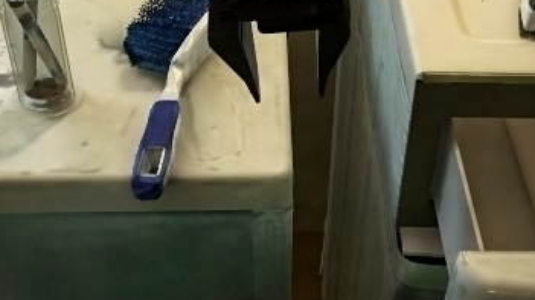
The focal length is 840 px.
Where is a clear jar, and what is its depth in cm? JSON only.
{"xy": [37, 57], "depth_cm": 65.4}
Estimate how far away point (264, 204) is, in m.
0.65
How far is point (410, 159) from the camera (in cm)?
66.0
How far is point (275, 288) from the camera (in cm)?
71.4
